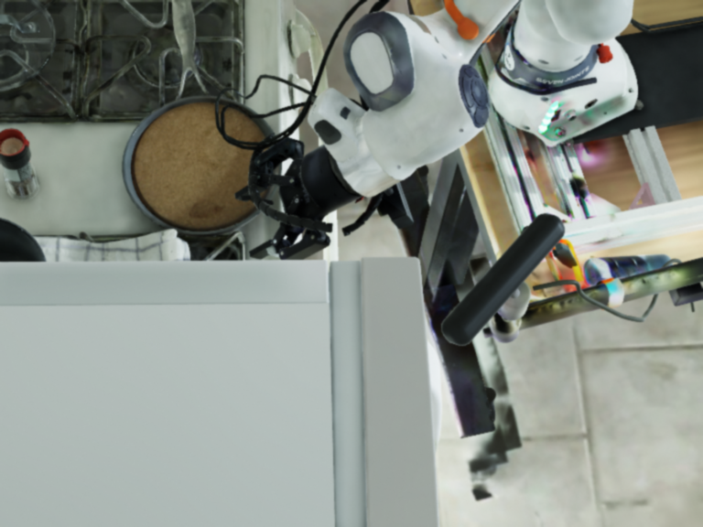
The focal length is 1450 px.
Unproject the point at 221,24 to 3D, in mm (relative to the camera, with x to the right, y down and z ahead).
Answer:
(-184, -337, 2037)

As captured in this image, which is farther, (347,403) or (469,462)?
(469,462)

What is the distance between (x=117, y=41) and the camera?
79.43 inches

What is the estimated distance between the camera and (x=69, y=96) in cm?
196.8

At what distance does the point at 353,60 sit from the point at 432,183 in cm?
137.1

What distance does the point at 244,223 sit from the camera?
1834mm

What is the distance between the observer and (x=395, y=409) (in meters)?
1.125

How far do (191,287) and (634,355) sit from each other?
180.3 cm

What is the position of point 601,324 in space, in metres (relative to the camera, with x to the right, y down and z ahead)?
(0.493, 0.120, 2.845)

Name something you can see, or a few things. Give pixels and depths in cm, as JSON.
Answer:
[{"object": "grate", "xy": [107, 83], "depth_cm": 192.0}, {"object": "spice jar", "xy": [17, 157], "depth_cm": 177.9}, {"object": "burner knob", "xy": [302, 36], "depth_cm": 207.0}]

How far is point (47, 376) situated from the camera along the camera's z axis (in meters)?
1.123

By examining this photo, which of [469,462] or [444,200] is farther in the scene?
[469,462]

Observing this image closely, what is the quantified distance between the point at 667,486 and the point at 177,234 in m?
1.264

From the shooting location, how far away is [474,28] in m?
1.657

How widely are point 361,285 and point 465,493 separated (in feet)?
5.184

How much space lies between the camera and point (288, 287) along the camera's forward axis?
1164mm

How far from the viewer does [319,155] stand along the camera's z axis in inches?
65.21

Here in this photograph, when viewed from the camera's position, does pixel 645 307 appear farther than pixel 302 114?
Yes
